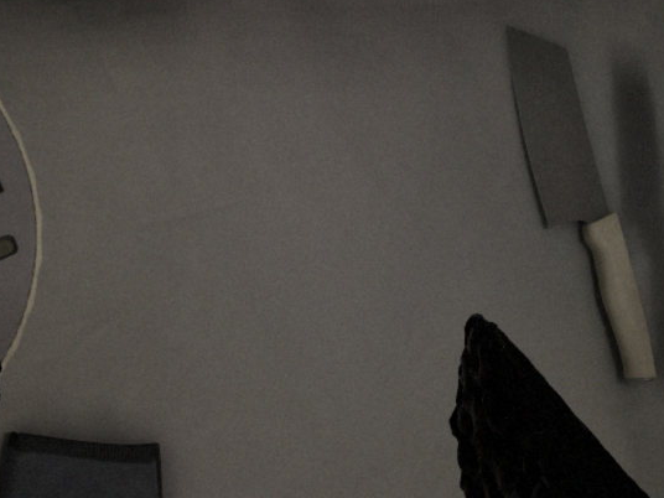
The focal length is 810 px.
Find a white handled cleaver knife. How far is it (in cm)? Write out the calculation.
Position in the image: (581, 183)
Edge pixels: (525, 31), (632, 381)
Span in the image = sqrt((632 - 525)^2 + (381 - 31)^2) = 366 px
Physical span: about 27.4 cm
Depth = focal length * physical span / span in the image = 810 * 27.4 / 366 = 60.6 cm
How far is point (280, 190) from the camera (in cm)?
50.6
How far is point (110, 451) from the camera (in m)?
0.41
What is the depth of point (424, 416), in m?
0.52
